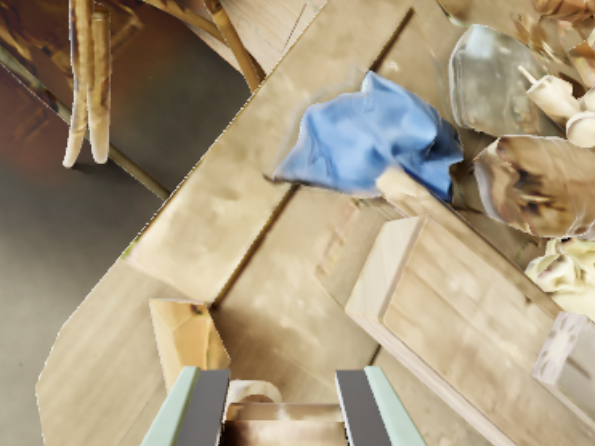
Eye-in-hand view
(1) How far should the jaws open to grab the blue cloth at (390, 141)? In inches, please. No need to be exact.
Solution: Approx. 4 inches
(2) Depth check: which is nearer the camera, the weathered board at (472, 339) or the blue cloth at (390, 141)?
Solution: The weathered board
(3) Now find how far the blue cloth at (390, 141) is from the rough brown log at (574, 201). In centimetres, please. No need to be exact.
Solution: Approx. 11 centimetres
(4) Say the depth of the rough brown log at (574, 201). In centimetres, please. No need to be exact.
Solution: Approx. 22 centimetres
